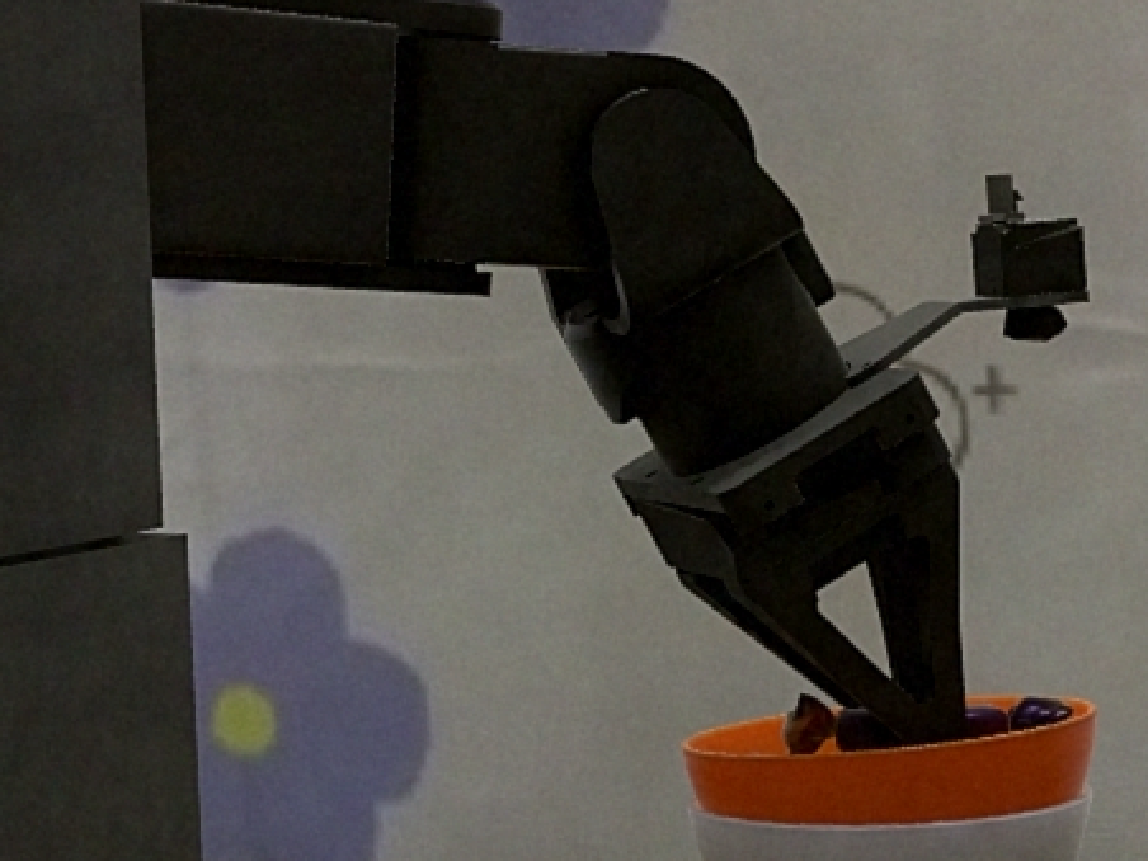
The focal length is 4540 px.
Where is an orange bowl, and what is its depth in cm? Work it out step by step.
Pixel: (1027, 780)
Endpoints: (690, 780), (1091, 752)
Size in the image = sqrt((1091 - 690)^2 + (780 - 752)^2) = 402 px
Real size ≈ 11.1 cm
Depth = focal length * real size / size in the image = 4540 * 11.1 / 402 = 125.4 cm
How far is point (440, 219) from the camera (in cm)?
117.2
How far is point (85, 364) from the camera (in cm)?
66.8
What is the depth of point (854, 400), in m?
1.209
